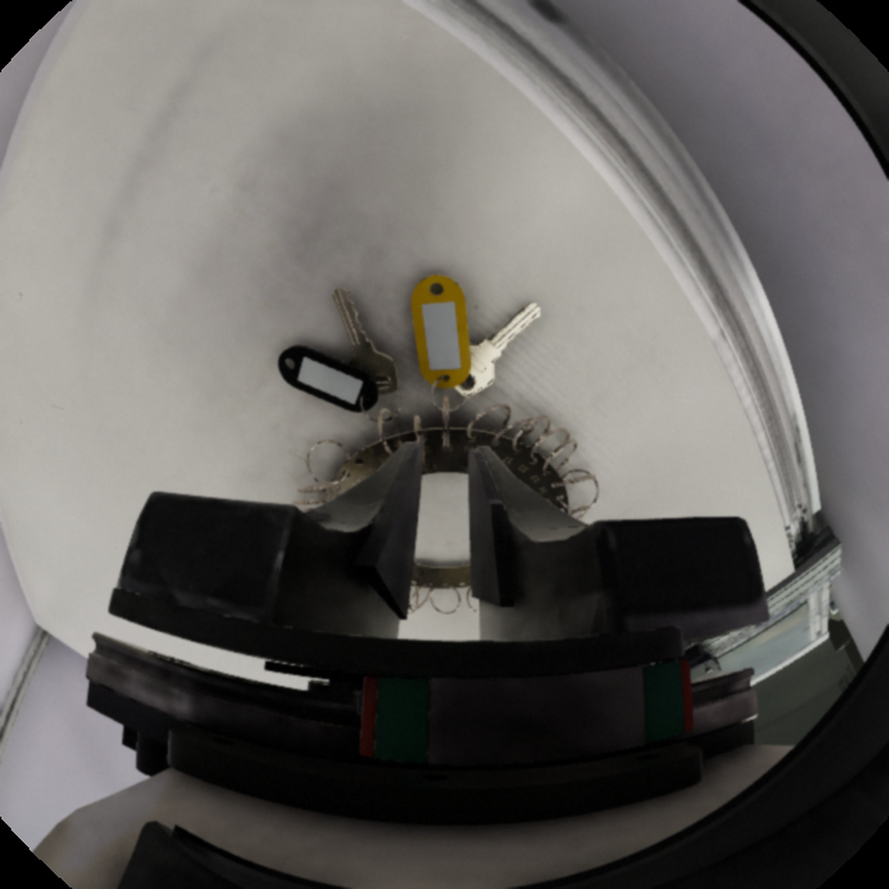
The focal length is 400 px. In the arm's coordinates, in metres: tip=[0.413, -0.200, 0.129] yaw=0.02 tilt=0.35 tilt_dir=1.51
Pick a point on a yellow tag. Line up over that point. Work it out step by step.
Yellow tag: pixel (439, 341)
Going straight down, the gripper lands at: (445, 386)
Error right in the image ≈ -0.003 m
Error up in the image ≈ 0.024 m
Image right, in the arm's axes = (cos(yaw), sin(yaw)) = (cos(0.02), sin(0.02)) = (1.000, 0.020)
Image up, in the arm's axes = (-sin(yaw), cos(yaw)) = (-0.020, 1.000)
Move = error right × image right + error up × image up = -0.003 × (1.000, 0.020) + 0.024 × (-0.020, 1.000) = (-0.003, 0.024) m
Target = tip + move = (0.413, -0.200) + (-0.003, 0.024) = (0.410, -0.176) m
Length of the move = √((-0.003)² + 0.024²) = 0.024 m
Lined up before the move (within 0.02 m)? 0.024 ≥ 0.02, so no
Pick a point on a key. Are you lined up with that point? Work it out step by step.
Key: pixel (379, 363)
Going straight down, the gripper lands at: (445, 386)
Error right in the image ≈ -0.029 m
Error up in the image ≈ 0.014 m
Image right, in the arm's axes = (cos(yaw), sin(yaw)) = (cos(0.02), sin(0.02)) = (1.000, 0.020)
Image up, in the arm's axes = (-sin(yaw), cos(yaw)) = (-0.020, 1.000)
Move = error right × image right + error up × image up = -0.029 × (1.000, 0.020) + 0.014 × (-0.020, 1.000) = (-0.029, 0.013) m
Target = tip + move = (0.413, -0.200) + (-0.029, 0.013) = (0.384, -0.187) m
Length of the move = √((-0.029)² + 0.013²) = 0.032 m
Lined up (within 0.02 m)? 0.032 ≥ 0.02, so no
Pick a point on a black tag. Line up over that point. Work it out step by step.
Black tag: pixel (306, 375)
Going straight down, the gripper lands at: (445, 386)
Error right in the image ≈ -0.063 m
Error up in the image ≈ 0.007 m
Image right, in the arm's axes = (cos(yaw), sin(yaw)) = (cos(0.02), sin(0.02)) = (1.000, 0.020)
Image up, in the arm's axes = (-sin(yaw), cos(yaw)) = (-0.020, 1.000)
Move = error right × image right + error up × image up = -0.063 × (1.000, 0.020) + 0.007 × (-0.020, 1.000) = (-0.063, 0.006) m
Target = tip + move = (0.413, -0.200) + (-0.063, 0.006) = (0.350, -0.194) m
Length of the move = √((-0.063)² + 0.006²) = 0.063 m
Lined up before the move (within 0.02 m)? 0.063 ≥ 0.02, so no
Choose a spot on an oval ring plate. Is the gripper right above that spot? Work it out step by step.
Oval ring plate: pixel (532, 475)
Going straight down, the gripper lands at: (445, 386)
Error right in the image ≈ 0.045 m
Error up in the image ≈ -0.045 m
Image right, in the arm's axes = (cos(yaw), sin(yaw)) = (cos(0.02), sin(0.02)) = (1.000, 0.020)
Image up, in the arm's axes = (-sin(yaw), cos(yaw)) = (-0.020, 1.000)
Move = error right × image right + error up × image up = 0.045 × (1.000, 0.020) + (-0.045) × (-0.020, 1.000) = (0.046, -0.044) m
Target = tip + move = (0.413, -0.200) + (0.046, -0.044) = (0.459, -0.244) m
Length of the move = √(0.046² + (-0.044)²) = 0.064 m
Lined up (within 0.02 m)? 0.064 ≥ 0.02, so no
